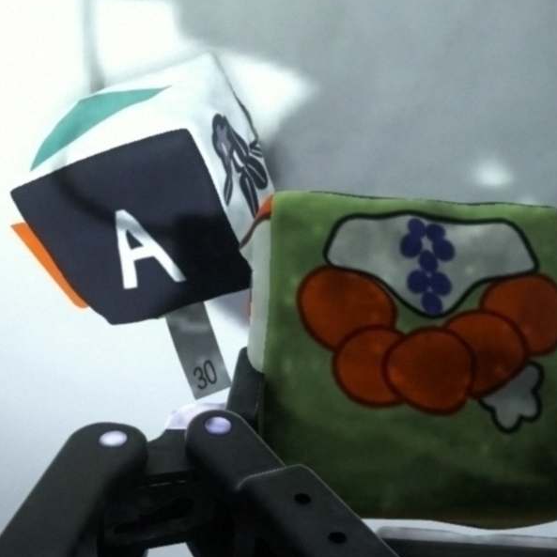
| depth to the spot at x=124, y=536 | 113 millimetres |
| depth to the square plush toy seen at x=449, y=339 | 145 millimetres |
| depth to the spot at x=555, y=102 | 291 millimetres |
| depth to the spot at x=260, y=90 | 292 millimetres |
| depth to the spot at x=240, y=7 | 270 millimetres |
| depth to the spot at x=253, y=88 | 291 millimetres |
